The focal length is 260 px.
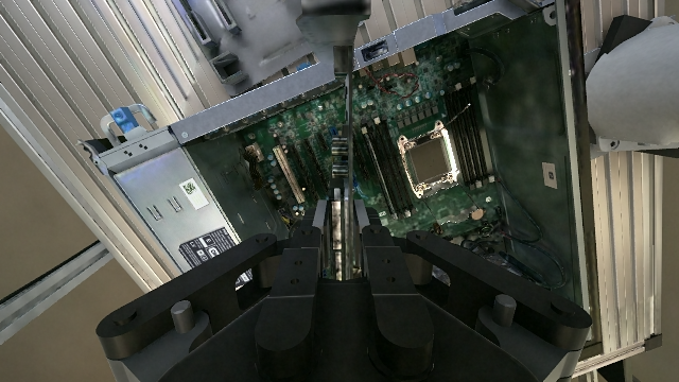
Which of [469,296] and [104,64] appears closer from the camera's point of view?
[469,296]

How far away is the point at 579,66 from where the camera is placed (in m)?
0.23

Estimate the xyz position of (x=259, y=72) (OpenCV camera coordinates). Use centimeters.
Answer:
(-10.8, -16.0, 35.6)

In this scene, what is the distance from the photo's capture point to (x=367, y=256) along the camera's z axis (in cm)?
8.6

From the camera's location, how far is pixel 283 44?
0.35 meters

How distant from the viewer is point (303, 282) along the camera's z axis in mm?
74

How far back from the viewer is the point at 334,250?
144 mm

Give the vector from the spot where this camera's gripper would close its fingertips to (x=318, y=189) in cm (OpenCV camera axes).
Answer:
(-3.2, -1.9, 24.5)

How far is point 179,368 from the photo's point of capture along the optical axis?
2.26 inches

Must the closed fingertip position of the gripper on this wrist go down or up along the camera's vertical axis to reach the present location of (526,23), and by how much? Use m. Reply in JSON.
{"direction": "up", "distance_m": 0.182}

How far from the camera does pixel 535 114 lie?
0.969 ft

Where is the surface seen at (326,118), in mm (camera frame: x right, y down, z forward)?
(-18, -101, 366)

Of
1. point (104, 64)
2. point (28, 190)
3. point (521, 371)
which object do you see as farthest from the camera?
point (28, 190)

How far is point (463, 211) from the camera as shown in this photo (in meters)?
0.37

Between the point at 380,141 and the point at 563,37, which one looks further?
the point at 380,141

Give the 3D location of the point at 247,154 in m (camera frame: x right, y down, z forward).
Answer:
(-0.117, -0.047, 0.337)

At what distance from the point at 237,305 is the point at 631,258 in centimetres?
77.1

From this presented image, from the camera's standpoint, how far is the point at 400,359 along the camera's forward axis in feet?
0.17

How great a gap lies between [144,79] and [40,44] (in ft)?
0.40

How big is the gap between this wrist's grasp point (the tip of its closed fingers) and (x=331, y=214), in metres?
0.02

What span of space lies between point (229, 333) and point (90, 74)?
450 mm

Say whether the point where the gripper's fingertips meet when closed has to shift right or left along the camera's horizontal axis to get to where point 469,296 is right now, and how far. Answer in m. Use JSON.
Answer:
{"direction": "right", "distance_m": 0.042}

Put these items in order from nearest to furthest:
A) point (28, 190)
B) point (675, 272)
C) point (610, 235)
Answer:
point (610, 235), point (28, 190), point (675, 272)

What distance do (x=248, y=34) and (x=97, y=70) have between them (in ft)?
0.67

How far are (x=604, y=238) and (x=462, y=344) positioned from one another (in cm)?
65.1

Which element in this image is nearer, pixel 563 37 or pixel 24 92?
pixel 563 37

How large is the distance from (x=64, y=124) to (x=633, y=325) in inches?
44.79
